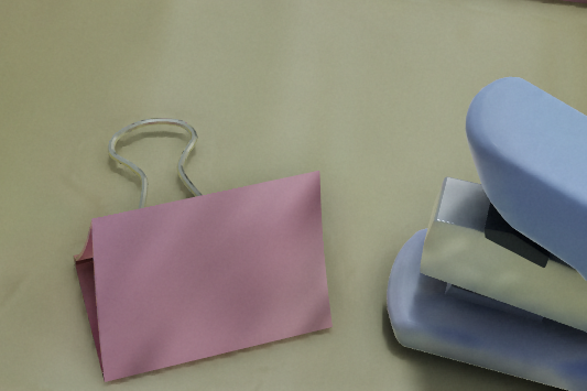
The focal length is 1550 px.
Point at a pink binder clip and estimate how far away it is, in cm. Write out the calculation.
Pixel: (227, 289)
Opposite edges: (73, 263), (320, 203)
Apparent size = √((320 - 73)² + (263 - 203)²) = 254 px
Physical size ≈ 5.4 cm
Depth = focal length × physical size / apparent size = 1550 × 5.4 / 254 = 33.0 cm
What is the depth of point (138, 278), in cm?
31.7
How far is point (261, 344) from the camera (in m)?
0.323
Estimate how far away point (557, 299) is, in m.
0.311
